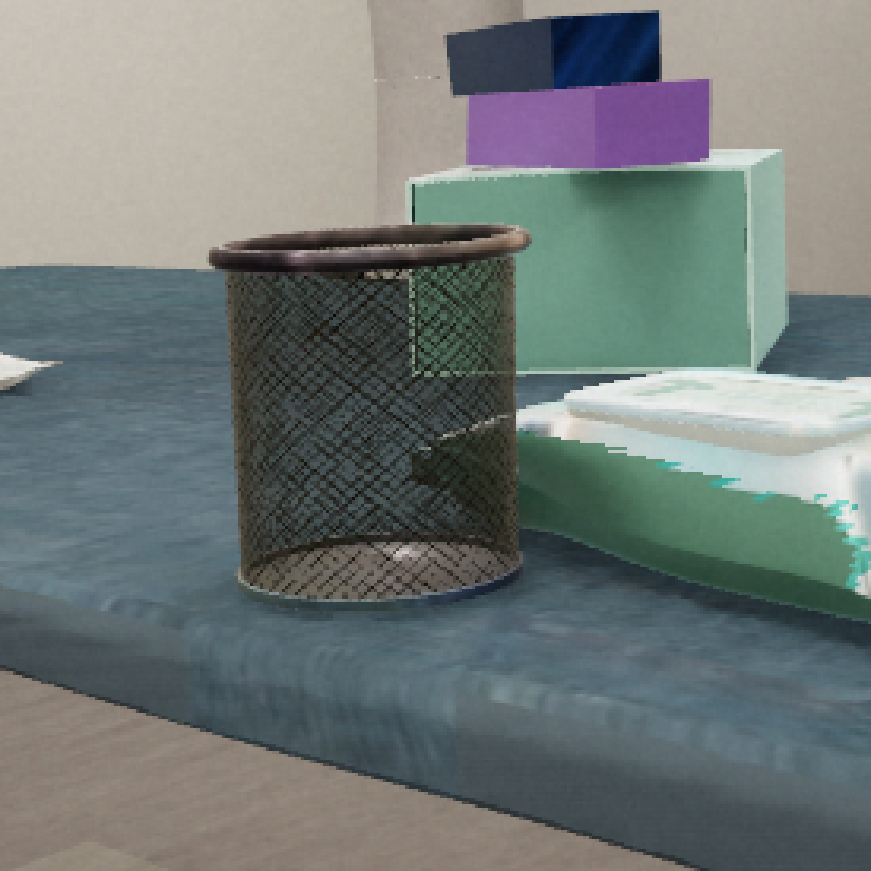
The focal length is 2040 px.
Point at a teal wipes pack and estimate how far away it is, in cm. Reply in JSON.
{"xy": [793, 527], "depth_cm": 51.3}
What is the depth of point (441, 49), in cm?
141.5
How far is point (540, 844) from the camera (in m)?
2.358
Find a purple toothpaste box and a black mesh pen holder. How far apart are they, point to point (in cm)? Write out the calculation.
Purple toothpaste box: at (533, 121), depth ≈ 98.7 cm
Black mesh pen holder: at (381, 356), depth ≈ 53.9 cm
Offset in the image plane ≈ 13.0 cm
Depth offset = 98.7 - 53.9 = 44.8 cm
Distance = sqrt(offset in the image plane^2 + depth offset^2) = sqrt(13.0^2 + 44.8^2) = 46.6 cm
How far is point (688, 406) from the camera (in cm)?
56.6
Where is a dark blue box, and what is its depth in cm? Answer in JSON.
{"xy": [593, 42], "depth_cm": 95.6}
